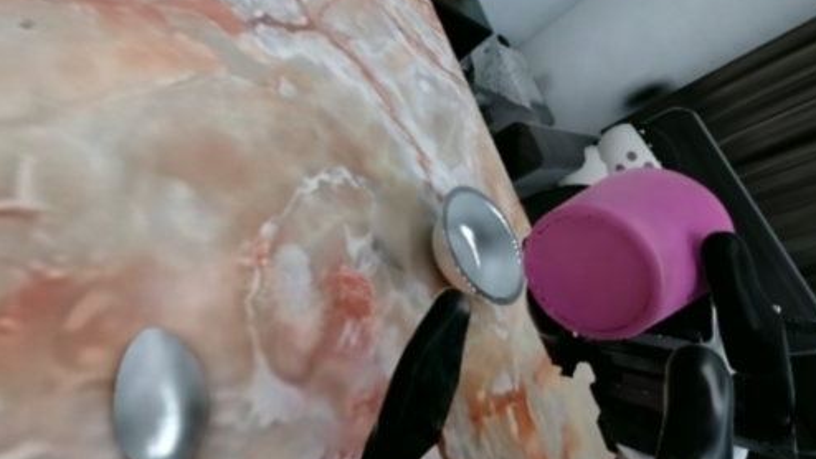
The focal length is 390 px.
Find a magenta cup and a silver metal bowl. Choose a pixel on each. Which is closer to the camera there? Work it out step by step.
Magenta cup: at (649, 227), depth ≈ 14.6 cm
Silver metal bowl: at (483, 231), depth ≈ 44.6 cm
Comparison: 14.6 < 44.6
Answer: magenta cup
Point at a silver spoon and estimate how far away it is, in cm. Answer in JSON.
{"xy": [172, 426], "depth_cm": 19.2}
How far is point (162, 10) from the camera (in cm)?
31.4
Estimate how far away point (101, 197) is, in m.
0.229
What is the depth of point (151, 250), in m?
0.233
